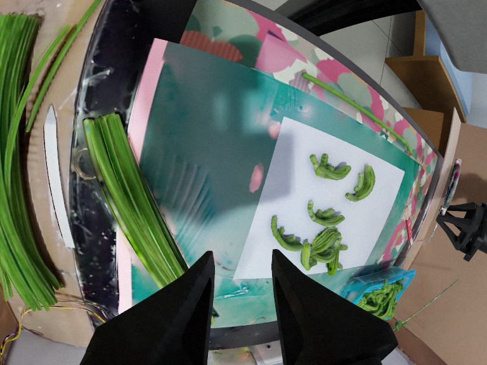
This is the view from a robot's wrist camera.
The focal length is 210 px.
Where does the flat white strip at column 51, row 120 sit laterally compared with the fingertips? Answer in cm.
left by 17.2
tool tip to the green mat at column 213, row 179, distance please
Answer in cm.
11.4
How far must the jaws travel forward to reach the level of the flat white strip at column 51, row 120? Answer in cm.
5.9
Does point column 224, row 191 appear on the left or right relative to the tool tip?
left
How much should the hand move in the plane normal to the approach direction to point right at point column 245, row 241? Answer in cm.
right by 0.4, then down by 8.0
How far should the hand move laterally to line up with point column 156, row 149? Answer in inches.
left by 3.1
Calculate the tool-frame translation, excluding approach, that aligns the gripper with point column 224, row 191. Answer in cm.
left by 1.8, then down by 1.2
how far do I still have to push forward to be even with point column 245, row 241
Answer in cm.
11.8
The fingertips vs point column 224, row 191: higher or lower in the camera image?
lower
